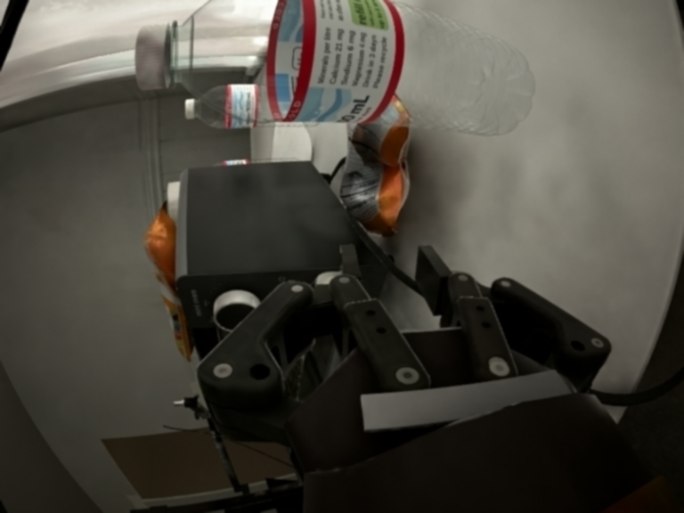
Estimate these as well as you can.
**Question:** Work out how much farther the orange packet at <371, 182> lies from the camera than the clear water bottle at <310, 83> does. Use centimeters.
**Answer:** Roughly 15.1 cm.

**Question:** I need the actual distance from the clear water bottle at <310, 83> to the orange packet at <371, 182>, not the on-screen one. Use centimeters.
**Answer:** Roughly 15.5 cm.

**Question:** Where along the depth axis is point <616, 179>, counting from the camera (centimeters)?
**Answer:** Roughly 11.1 cm.

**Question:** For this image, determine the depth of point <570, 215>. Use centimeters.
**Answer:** Roughly 14.0 cm.

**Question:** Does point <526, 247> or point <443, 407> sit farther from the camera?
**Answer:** Point <526, 247>.

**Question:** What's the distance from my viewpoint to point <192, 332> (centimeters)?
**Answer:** Roughly 29.1 cm.

